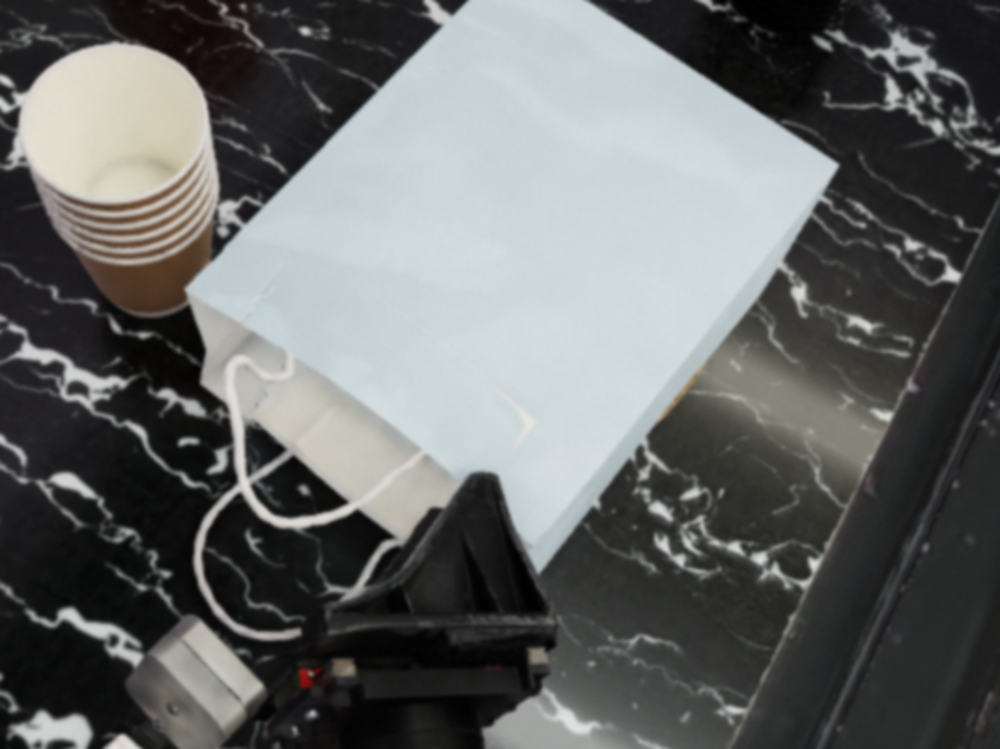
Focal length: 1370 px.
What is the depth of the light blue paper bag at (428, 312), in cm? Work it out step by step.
True size ≈ 21.3 cm
Opposite edges: (277, 192), (622, 466)
Size in the image = sqrt((622 - 277)^2 + (466 - 192)^2) = 441 px
Depth = focal length * true size / size in the image = 1370 * 21.3 / 441 = 66.2 cm
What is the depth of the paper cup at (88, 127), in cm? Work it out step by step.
True size ≈ 8.7 cm
Opposite edges: (19, 127), (207, 127)
Size in the image = 207 - 19 = 188 px
Depth = focal length * true size / size in the image = 1370 * 8.7 / 188 = 63.4 cm
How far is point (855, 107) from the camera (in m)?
0.864
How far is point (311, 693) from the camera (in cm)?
50.6
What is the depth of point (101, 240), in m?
0.661
